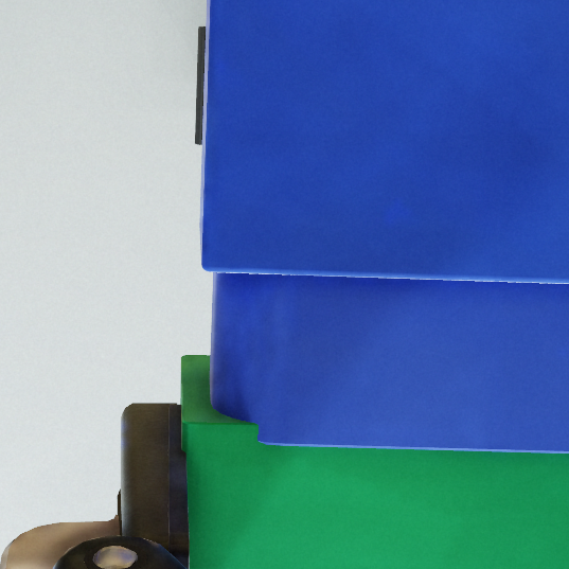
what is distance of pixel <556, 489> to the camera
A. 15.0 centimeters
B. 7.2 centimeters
A

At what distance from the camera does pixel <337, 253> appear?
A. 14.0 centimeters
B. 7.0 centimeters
A

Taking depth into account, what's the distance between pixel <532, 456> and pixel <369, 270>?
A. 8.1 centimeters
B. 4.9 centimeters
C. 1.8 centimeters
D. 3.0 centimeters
D

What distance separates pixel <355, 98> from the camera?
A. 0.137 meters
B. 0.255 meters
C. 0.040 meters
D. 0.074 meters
A

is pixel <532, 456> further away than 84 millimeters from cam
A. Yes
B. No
A

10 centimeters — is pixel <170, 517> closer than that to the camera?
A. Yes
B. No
B

